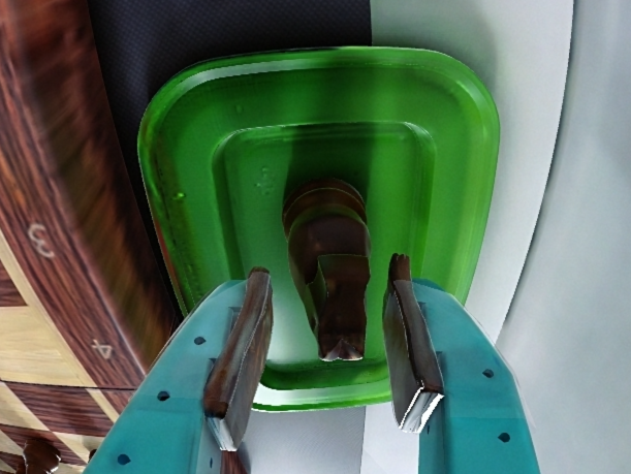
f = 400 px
the dark brown knight seen at 317,276 depth (from camera)	2.6 in.
3D distance between pixel 241,18 and pixel 178,93	0.7 in.
depth reading for pixel 433,224	3.4 in.
pixel 187,175 observed depth	2.9 in.
viewer distance to pixel 241,18	2.6 in.
